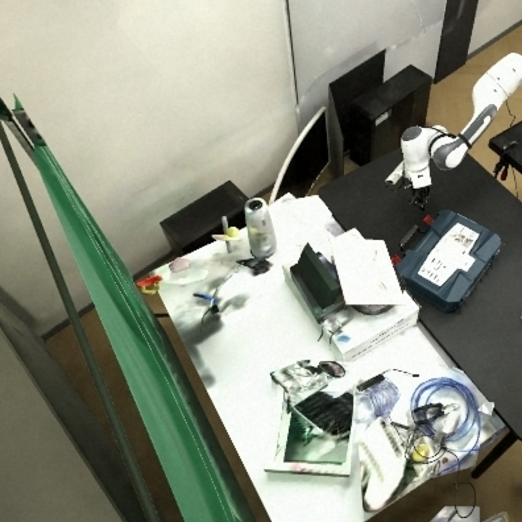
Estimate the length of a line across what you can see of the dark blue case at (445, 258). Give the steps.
Physical span: about 32.8 cm
Endpoints: (406, 235), (479, 279)
Span in the image = sqrt((479 - 406)^2 + (279 - 235)^2) = 85 px
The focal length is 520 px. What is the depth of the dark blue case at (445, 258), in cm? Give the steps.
Depth = focal length * physical span / span in the image = 520 * 32.8 / 85 = 200.7 cm
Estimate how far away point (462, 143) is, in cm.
172.3
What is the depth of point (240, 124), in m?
2.68
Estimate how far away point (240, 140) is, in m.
2.75
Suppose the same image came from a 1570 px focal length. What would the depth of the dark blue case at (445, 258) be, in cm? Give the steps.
Depth = focal length * physical span / span in the image = 1570 * 32.8 / 85 = 605.8 cm
